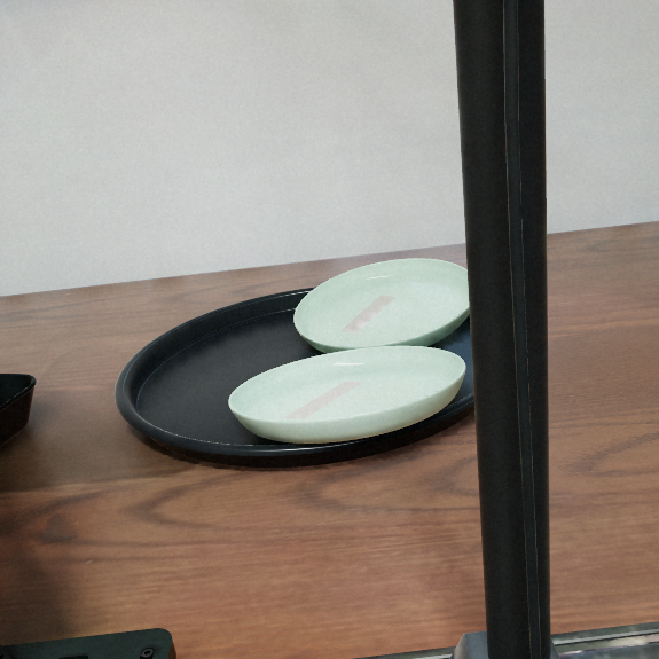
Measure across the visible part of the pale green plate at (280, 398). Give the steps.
Physical size: about 18.2 cm
Edge pixels: (234, 414), (464, 376)
Apparent size = sqrt((464 - 234)^2 + (414 - 376)^2) = 233 px
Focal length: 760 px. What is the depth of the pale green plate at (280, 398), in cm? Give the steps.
Distance from the camera = focal length * physical size / apparent size = 760 * 18.2 / 233 = 59.4 cm
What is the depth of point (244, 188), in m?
1.005
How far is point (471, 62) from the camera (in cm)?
20.9
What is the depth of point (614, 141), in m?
1.002
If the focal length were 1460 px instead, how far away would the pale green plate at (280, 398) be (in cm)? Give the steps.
Distance from the camera = focal length * physical size / apparent size = 1460 * 18.2 / 233 = 114.0 cm
